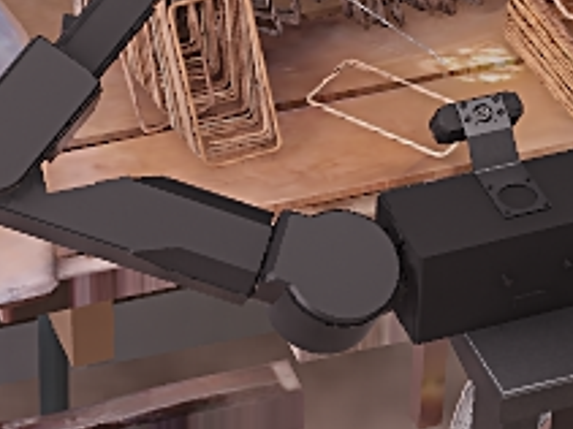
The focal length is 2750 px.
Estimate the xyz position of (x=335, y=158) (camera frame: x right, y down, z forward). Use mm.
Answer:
(57, -65, 3218)

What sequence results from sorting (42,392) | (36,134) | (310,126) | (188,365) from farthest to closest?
(188,365), (42,392), (310,126), (36,134)

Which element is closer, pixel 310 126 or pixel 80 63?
pixel 80 63

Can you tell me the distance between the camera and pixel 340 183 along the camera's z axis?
10.443 ft

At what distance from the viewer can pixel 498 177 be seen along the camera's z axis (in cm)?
280.3

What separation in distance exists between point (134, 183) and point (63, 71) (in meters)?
0.13

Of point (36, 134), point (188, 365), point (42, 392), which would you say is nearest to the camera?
point (36, 134)

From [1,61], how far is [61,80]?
2.088 ft

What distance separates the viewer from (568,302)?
2.83m

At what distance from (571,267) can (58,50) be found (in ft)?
1.84

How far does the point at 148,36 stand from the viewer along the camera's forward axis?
10.627 ft

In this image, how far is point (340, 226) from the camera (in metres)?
2.73

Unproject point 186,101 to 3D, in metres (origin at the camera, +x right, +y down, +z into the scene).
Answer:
(-0.117, -0.131, 3.192)

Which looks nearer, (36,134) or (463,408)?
(36,134)

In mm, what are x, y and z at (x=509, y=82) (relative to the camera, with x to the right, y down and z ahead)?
(271, -160, 3339)

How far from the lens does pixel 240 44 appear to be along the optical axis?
10.682 feet

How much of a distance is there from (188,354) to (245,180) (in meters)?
1.29

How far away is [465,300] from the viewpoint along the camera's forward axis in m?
2.77

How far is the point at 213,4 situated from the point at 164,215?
24.79 inches

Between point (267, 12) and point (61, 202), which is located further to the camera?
point (267, 12)

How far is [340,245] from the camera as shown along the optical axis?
2.72m

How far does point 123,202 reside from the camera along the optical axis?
8.889 ft

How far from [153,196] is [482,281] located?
342 mm
